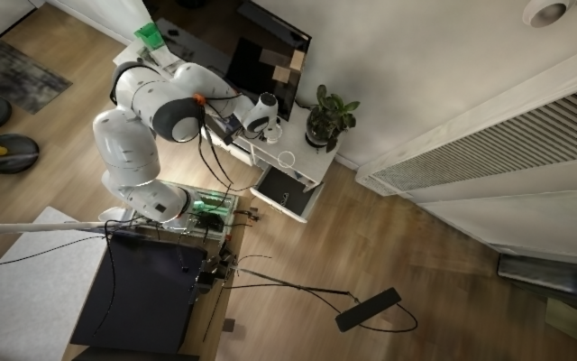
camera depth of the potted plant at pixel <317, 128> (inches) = 36
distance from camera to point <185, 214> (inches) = 32
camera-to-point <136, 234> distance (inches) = 34
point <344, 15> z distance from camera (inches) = 29
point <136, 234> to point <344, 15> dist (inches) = 55
